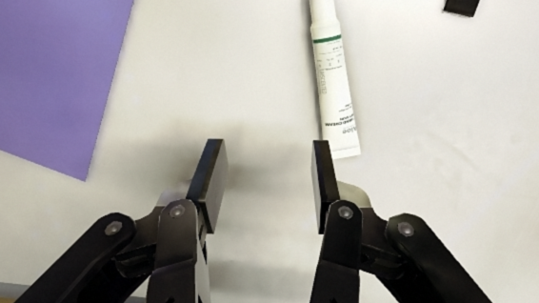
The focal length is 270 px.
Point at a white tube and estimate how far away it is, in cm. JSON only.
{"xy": [335, 88], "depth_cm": 21.5}
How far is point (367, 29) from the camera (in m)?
0.22
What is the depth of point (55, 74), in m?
0.23
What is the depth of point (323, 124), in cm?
23.5
